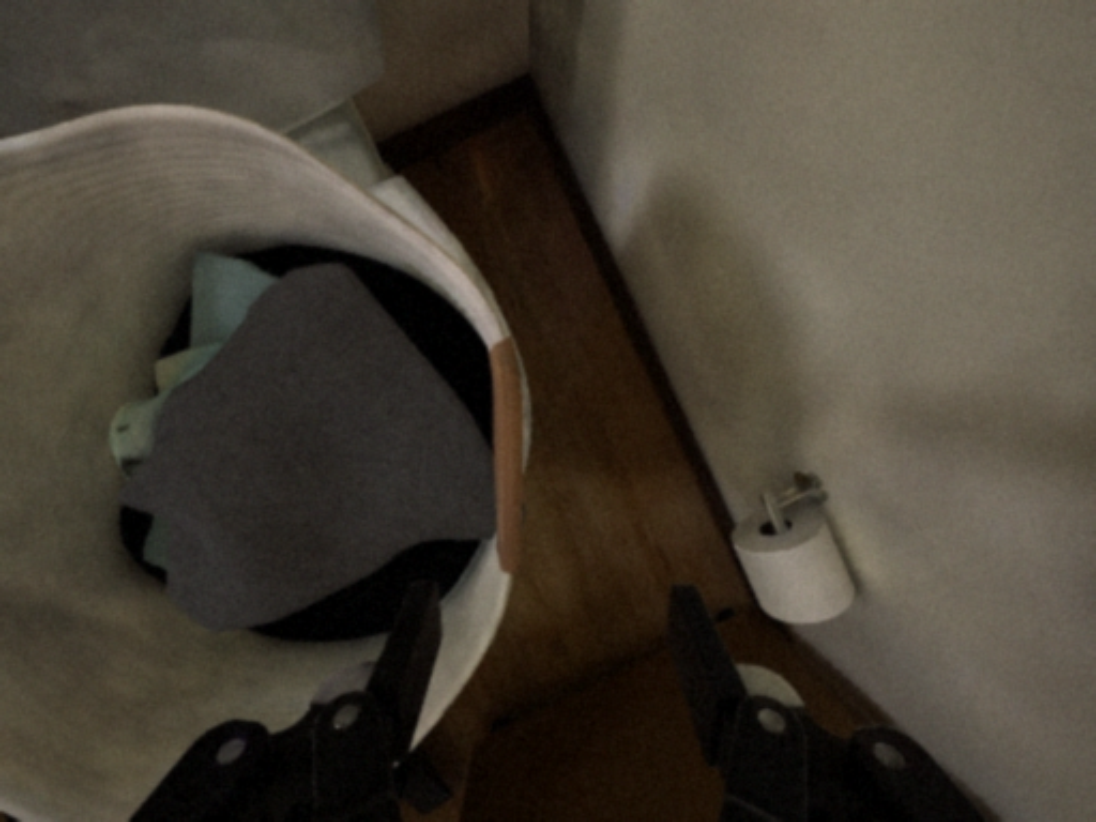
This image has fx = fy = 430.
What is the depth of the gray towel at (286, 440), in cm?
30.4
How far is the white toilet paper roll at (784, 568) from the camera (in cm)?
52.8
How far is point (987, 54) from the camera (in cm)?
21.5
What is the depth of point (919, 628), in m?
0.486
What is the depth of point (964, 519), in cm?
35.8
